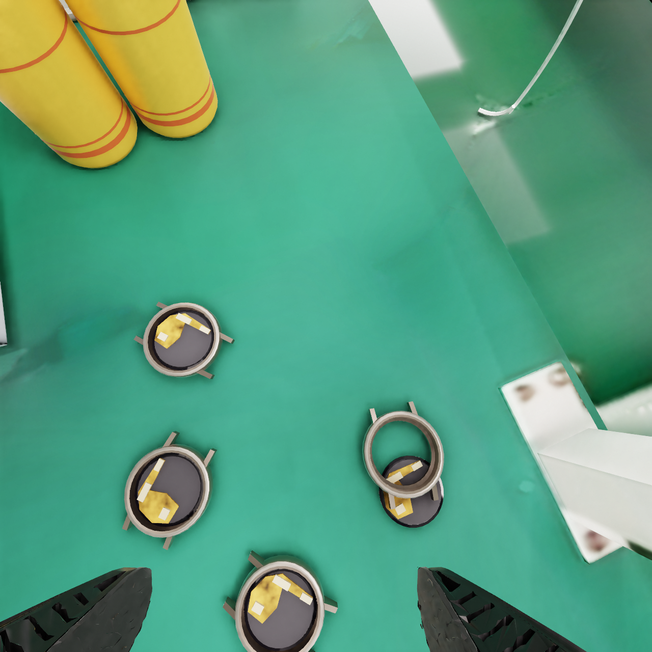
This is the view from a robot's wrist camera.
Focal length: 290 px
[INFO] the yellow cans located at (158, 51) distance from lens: 15.7 cm
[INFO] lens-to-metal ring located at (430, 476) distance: 16.2 cm
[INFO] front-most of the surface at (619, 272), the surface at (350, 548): the surface at (350, 548)
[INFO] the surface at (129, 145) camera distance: 20.0 cm
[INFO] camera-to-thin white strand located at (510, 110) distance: 21.4 cm
